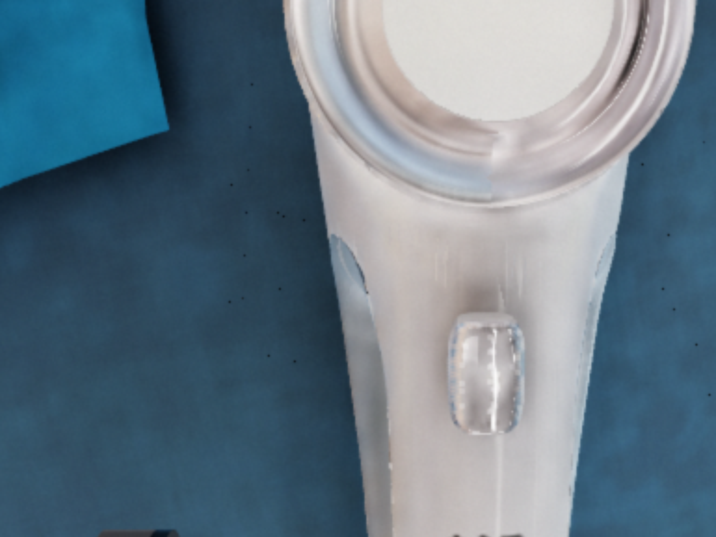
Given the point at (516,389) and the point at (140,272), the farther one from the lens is the point at (140,272).
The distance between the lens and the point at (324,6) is 148 millimeters.
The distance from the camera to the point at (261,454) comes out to 269 millimeters.
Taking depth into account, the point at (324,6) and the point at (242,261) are 118 millimeters apart.
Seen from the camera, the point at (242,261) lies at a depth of 259 millimeters.
